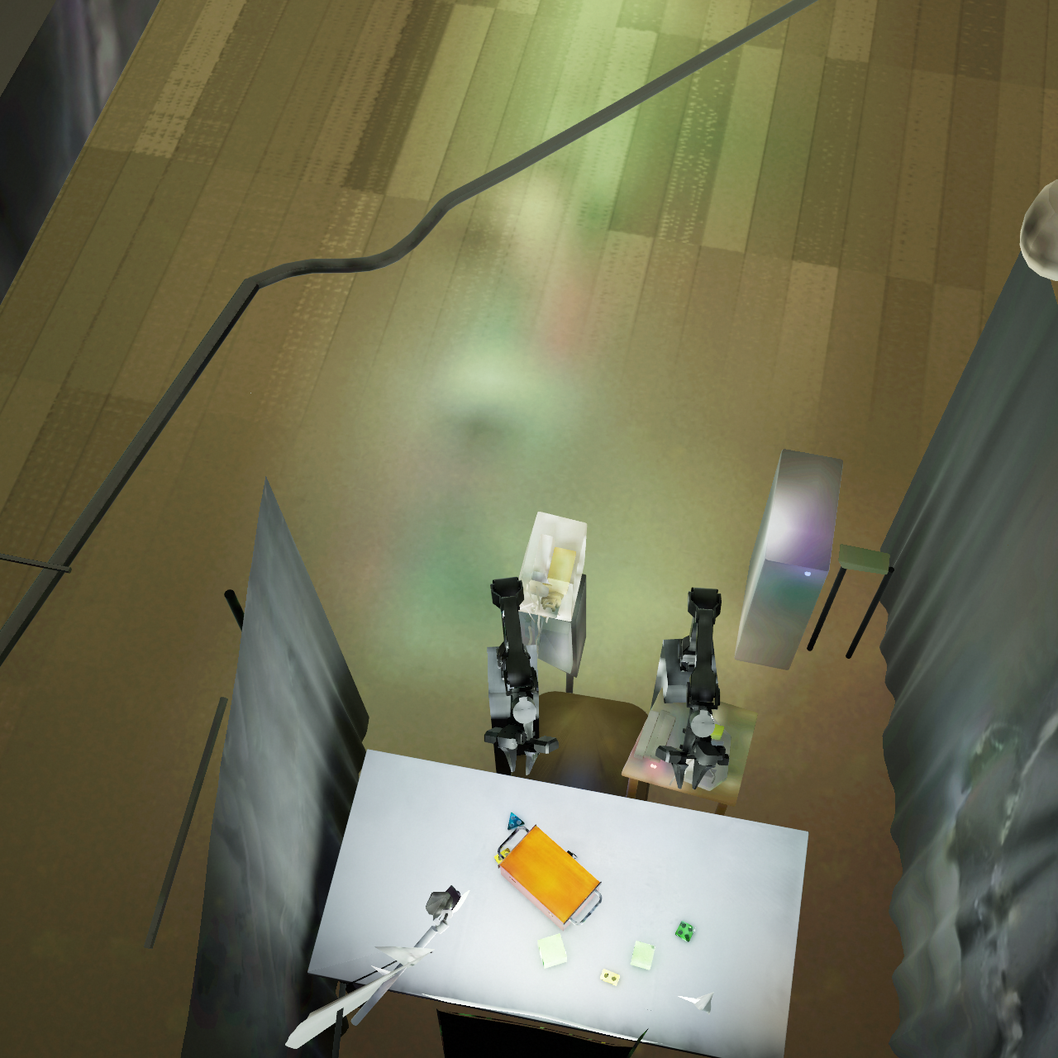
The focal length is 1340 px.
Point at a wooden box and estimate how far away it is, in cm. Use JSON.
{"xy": [557, 870], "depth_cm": 337.5}
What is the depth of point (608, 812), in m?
3.545
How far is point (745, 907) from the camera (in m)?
3.422
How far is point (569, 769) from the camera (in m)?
4.148
